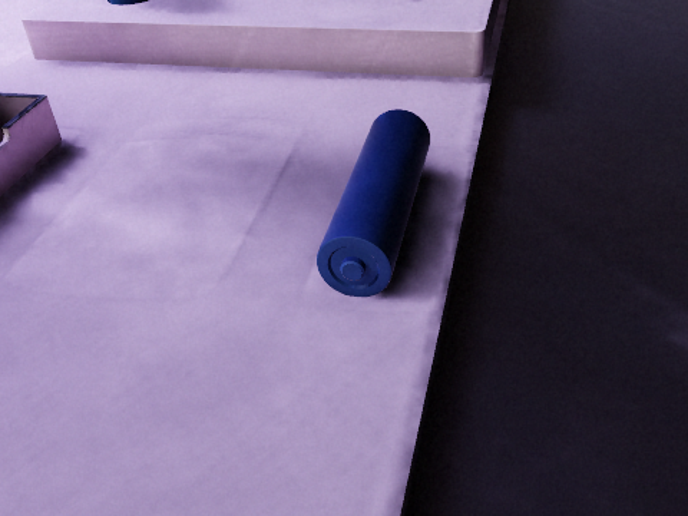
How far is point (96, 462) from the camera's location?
0.11 metres

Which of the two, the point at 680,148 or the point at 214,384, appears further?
the point at 680,148

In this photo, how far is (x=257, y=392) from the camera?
0.12 meters

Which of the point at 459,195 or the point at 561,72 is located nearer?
the point at 459,195

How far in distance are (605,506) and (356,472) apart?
37 millimetres

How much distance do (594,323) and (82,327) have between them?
97 millimetres

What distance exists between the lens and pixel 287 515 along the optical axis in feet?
0.34

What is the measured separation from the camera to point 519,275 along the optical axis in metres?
0.15

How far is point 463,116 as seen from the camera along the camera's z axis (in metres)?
0.19

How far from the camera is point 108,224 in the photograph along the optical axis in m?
0.17

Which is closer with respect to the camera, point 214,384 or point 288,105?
point 214,384

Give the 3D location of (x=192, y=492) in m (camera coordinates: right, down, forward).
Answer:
(-0.022, 0.035, 0.108)

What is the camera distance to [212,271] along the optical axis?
14.9 centimetres

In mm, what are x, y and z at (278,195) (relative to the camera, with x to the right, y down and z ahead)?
(-15, -14, 170)

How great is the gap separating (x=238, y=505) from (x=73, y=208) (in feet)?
0.31

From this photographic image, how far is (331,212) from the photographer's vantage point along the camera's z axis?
16.3cm

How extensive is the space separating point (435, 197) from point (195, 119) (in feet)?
0.25
